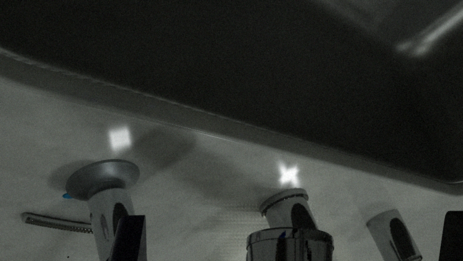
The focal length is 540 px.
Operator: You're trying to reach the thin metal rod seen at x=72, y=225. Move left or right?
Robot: left
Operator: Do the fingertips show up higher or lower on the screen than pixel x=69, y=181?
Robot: lower
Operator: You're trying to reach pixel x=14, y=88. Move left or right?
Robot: left
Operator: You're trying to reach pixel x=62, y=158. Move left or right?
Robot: left
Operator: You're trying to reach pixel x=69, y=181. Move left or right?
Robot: left
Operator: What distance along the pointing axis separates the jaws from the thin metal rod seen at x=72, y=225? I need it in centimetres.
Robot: ~23.0 centimetres
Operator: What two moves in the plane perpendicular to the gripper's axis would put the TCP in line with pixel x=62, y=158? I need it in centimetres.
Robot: left: 11.1 centimetres and down: 3.6 centimetres
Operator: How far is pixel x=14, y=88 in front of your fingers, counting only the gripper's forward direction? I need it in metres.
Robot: ~0.127 metres
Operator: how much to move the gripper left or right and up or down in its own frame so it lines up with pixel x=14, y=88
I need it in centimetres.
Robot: left: 11.9 centimetres and up: 1.9 centimetres
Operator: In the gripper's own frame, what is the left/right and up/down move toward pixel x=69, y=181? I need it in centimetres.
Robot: left: 11.1 centimetres and down: 5.7 centimetres
